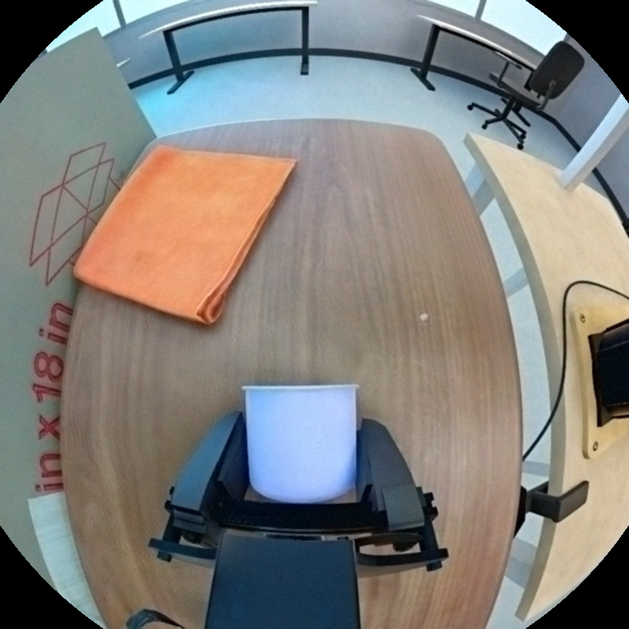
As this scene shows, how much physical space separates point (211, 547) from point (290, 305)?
12.6 centimetres

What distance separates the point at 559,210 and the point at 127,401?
1.549ft

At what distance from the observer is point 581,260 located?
0.182 meters

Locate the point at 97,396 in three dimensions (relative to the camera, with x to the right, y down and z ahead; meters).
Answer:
(-0.143, 0.054, 0.124)

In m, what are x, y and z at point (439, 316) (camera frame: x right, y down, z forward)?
(0.076, 0.001, 0.147)

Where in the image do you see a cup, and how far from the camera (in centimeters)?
(280, 427), 8.3 centimeters

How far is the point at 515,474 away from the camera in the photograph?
0.367 ft

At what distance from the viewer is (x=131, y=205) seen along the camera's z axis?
16.5 centimetres

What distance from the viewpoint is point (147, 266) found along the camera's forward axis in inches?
5.68

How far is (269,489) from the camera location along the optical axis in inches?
3.07

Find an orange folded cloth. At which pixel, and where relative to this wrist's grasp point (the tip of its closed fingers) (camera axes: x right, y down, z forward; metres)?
[174,201], offset (-0.101, -0.141, 0.056)

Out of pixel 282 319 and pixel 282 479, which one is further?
pixel 282 319

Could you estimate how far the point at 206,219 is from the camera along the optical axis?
0.520ft

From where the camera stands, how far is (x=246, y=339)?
0.460 feet

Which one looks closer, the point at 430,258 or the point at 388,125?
the point at 430,258

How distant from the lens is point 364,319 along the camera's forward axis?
145 mm

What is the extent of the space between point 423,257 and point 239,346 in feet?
0.420

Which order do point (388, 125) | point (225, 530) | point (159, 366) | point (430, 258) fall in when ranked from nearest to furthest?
point (225, 530), point (159, 366), point (430, 258), point (388, 125)

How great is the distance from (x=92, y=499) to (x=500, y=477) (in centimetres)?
27.0
